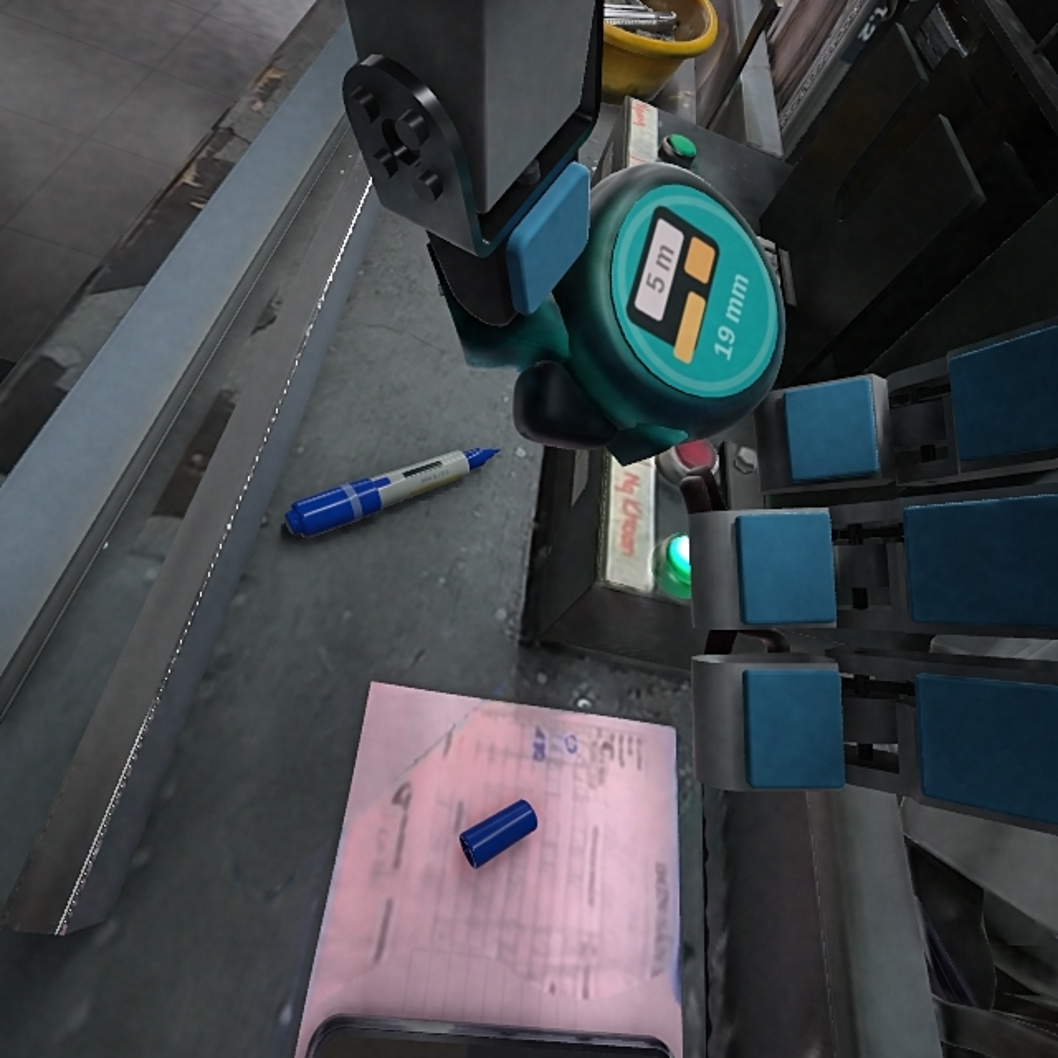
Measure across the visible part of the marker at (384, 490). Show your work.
Real span ≈ 13.3 cm
Endpoints: (286, 525), (500, 449)
Span in pixels = √((500 − 286)² + (525 − 449)²) = 227 px
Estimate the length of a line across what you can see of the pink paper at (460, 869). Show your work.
Real span ≈ 16.3 cm
Endpoints: (333, 869), (679, 869)
Span in pixels = 679 − 333 = 346 px
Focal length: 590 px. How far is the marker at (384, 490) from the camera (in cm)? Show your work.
Distance = focal length × real span ÷ span in pixels = 590 × 13.3 ÷ 227 = 34.6 cm
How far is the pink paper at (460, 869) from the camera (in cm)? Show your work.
Distance = focal length × real span ÷ span in pixels = 590 × 16.3 ÷ 346 = 27.8 cm
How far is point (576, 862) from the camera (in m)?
0.279
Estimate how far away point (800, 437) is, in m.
0.140
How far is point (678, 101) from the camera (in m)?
0.690
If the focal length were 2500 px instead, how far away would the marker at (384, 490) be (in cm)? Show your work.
Distance = focal length × real span ÷ span in pixels = 2500 × 13.3 ÷ 227 = 146.5 cm
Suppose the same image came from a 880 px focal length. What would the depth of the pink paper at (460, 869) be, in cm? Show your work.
Distance = focal length × real span ÷ span in pixels = 880 × 16.3 ÷ 346 = 41.5 cm
